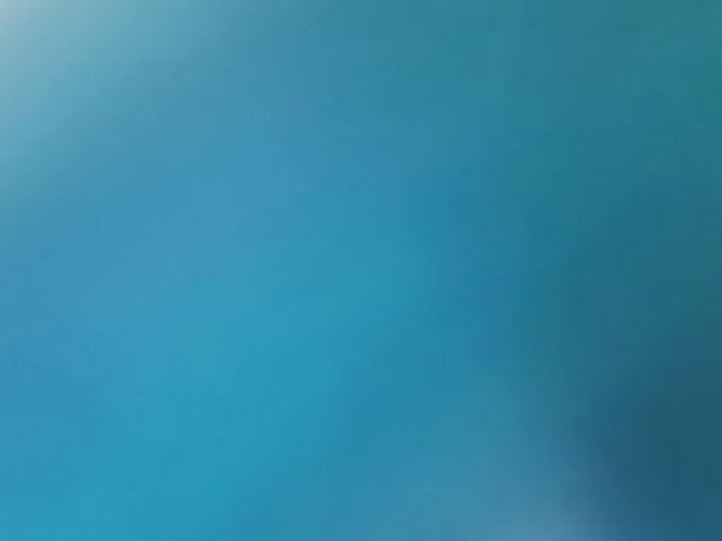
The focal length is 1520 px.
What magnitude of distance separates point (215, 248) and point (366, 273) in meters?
0.022

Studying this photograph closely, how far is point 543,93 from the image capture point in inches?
8.81

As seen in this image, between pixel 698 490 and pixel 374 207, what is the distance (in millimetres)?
61

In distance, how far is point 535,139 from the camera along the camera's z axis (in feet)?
0.725

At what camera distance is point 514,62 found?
0.226 meters

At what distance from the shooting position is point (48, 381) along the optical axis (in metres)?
0.217

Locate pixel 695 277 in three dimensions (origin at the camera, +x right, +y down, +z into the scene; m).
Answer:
(0.047, 0.001, 0.210)

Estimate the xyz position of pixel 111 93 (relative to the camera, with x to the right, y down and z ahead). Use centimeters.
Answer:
(-3.8, -2.7, 23.3)

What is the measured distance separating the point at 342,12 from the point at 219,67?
2.1 cm

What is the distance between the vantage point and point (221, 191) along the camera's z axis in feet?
0.736

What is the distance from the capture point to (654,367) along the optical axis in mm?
205

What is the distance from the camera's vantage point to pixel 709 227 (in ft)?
0.696

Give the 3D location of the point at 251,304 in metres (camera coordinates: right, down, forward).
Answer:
(-0.015, 0.005, 0.217)

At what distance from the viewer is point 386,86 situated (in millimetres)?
228

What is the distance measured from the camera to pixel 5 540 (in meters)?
0.209
